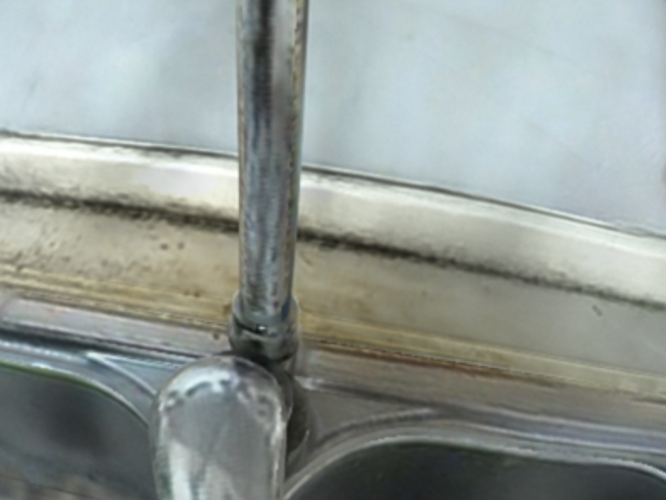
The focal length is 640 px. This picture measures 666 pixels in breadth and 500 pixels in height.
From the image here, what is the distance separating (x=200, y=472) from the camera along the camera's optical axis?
0.195 m

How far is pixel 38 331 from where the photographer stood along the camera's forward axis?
310 millimetres

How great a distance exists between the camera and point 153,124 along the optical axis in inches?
14.13

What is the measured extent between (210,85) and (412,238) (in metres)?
0.145

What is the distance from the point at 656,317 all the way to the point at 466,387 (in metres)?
0.161

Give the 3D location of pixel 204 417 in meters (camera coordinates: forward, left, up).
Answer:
(0.210, 0.044, -0.058)

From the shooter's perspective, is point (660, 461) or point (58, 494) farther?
point (58, 494)

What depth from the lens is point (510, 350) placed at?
34.8cm

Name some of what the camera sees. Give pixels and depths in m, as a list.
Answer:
- tap lever (210, 424): 0.209 m

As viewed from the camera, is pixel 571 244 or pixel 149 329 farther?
pixel 571 244

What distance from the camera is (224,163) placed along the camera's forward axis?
36.2 cm

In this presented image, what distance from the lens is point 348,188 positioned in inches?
14.19

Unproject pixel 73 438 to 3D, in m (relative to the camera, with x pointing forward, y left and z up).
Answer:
(0.349, 0.155, -0.113)

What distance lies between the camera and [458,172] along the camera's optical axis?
36.6 cm

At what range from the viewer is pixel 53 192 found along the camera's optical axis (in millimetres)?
375

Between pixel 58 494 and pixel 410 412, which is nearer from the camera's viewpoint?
pixel 410 412

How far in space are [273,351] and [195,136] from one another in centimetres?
17.0

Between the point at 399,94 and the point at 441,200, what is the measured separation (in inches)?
2.67
